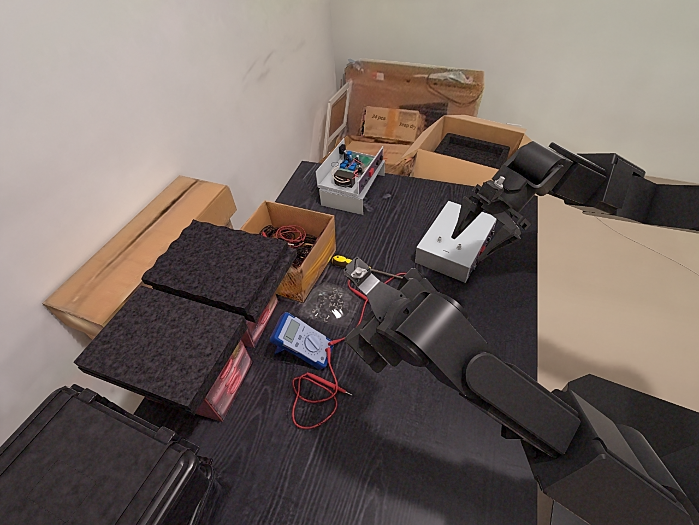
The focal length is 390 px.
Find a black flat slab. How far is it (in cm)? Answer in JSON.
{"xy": [239, 338], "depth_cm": 76.3}
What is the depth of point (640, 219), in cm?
81.9
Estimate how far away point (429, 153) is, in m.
1.397
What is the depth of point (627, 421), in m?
1.258
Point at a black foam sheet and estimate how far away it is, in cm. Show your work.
Position in the image: (149, 341)
Opposite edges: (140, 391), (177, 296)
Size in the image = sqrt((177 - 140)^2 + (391 - 296)^2) = 102 px
Real size: about 19.6 cm
Distance = focal length * real size / size in the image = 390 * 19.6 / 102 = 74.9 cm
